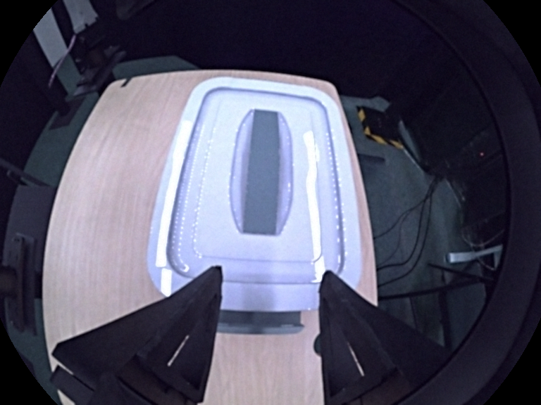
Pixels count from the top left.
depth from camera for the spot at (274, 197)
Give it in cm. Round it. Tell me briefly.
Roughly 15 cm from the viewpoint.
depth from camera for the spot at (214, 14)
Give it in cm. Round it. Tell me briefly.
Roughly 76 cm from the viewpoint.
depth from camera for the spot at (94, 100)
Give it in cm. Round it. Tell me briefly.
Roughly 103 cm from the viewpoint.
